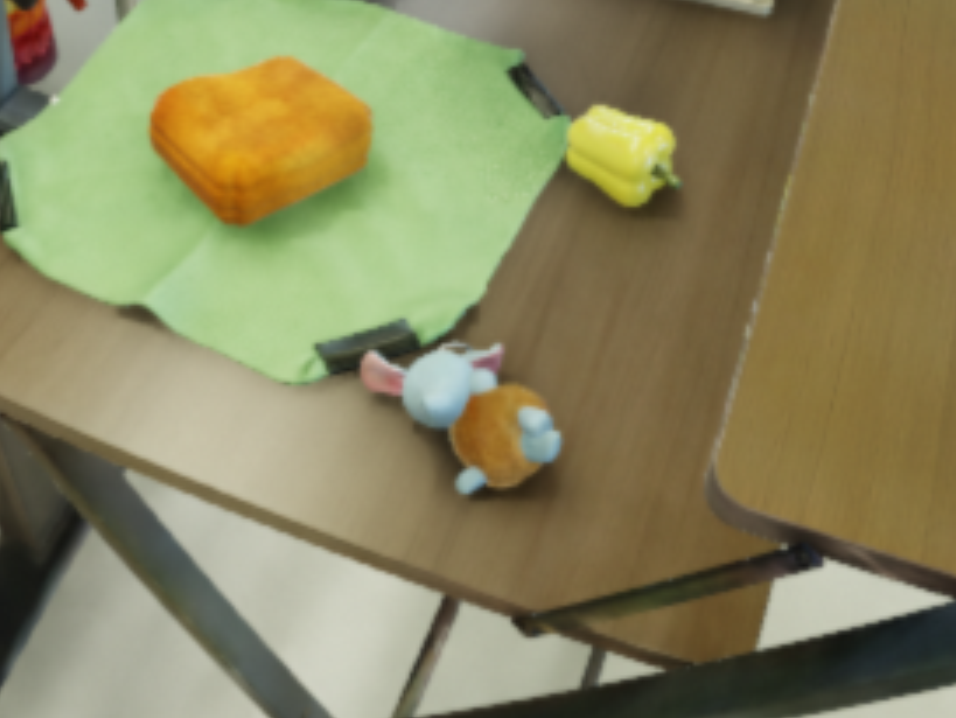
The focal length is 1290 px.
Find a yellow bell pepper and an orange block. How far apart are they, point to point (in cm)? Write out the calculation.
Yellow bell pepper: pixel (639, 162), depth ≈ 71.6 cm
Orange block: pixel (306, 127), depth ≈ 67.0 cm
Difference across the image ≈ 17.8 cm
Depth difference = 71.6 - 67.0 = 4.6 cm
Straight-line distance = √(difference across the image² + depth difference²) = √(17.8² + 4.6²) = 18.4 cm
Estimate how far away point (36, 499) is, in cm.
111.4
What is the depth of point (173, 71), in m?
0.753
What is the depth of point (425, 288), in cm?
67.0
